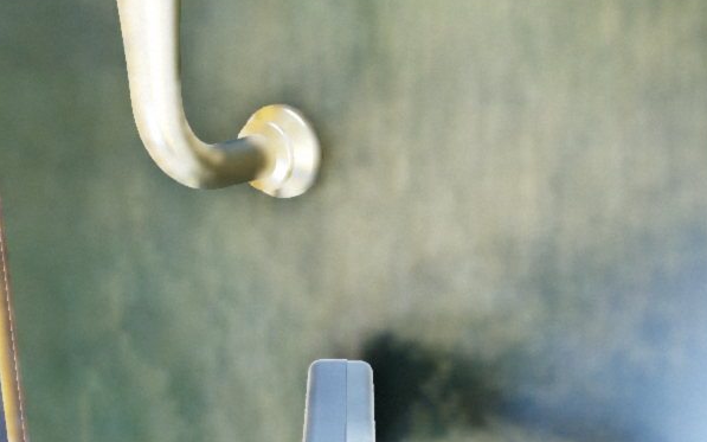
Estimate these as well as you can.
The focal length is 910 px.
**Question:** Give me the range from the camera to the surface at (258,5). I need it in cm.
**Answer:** 15.7 cm

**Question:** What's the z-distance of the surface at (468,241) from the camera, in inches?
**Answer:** 5.7 in

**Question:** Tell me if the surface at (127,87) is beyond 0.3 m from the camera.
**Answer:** no

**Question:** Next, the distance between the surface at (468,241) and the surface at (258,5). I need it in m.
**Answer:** 0.054 m

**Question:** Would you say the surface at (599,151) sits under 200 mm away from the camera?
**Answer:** yes

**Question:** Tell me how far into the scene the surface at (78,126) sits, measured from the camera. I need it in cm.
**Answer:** 18.9 cm

